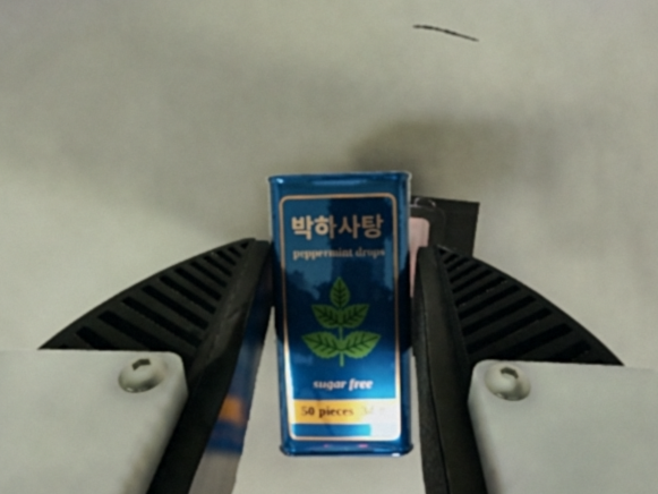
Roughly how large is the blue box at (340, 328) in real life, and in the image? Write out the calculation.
Real size ~ 7.8 cm
Edge pixels: (338, 173), (342, 456)
Size in the image = sqrt((342 - 338)**2 + (456 - 173)**2) = 283 px
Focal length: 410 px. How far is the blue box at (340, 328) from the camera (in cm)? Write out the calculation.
Depth = focal length * real size / size in the image = 410 * 7.8 / 283 = 11.3 cm
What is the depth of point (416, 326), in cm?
10.9
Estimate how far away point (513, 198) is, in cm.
14.6
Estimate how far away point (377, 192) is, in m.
0.107
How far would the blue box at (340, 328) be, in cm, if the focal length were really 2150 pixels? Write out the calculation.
Depth = focal length * real size / size in the image = 2150 * 7.8 / 283 = 59.3 cm
